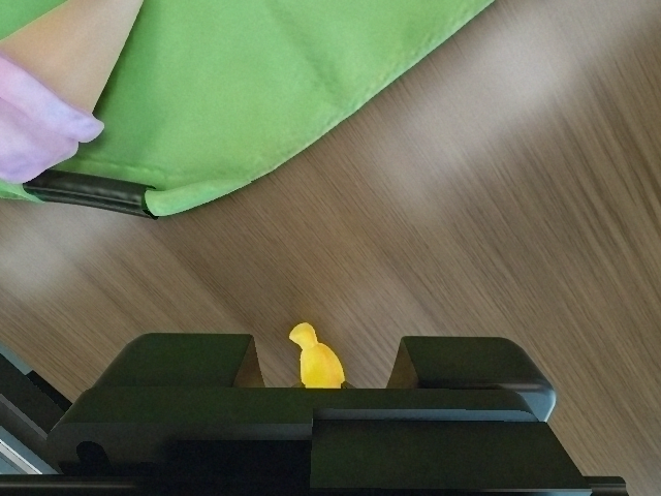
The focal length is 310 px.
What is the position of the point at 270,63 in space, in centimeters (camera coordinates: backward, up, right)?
(-12.3, 7.2, -2.4)

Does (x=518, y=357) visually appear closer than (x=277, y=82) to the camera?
Yes

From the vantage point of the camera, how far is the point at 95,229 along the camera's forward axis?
145mm

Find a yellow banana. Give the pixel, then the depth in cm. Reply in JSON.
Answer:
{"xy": [322, 364], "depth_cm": 13.7}

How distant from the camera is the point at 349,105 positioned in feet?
0.414

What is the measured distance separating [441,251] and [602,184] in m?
0.073

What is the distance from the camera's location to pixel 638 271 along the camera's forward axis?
14.7 cm

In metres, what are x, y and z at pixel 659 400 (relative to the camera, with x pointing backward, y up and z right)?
(-0.168, -0.081, 0.175)

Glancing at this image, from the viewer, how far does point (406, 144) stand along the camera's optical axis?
133mm

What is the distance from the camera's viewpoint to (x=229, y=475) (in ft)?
0.124

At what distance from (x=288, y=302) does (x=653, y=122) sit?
0.570 ft

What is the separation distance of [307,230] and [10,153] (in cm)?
10.3

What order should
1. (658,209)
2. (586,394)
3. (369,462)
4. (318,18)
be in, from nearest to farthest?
(369,462) → (318,18) → (658,209) → (586,394)

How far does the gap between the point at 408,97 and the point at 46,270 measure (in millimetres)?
184

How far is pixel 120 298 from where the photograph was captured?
0.506ft

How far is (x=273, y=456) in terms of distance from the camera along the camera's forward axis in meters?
0.042

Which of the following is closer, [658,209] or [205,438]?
[205,438]

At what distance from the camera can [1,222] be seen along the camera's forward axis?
14.4 centimetres
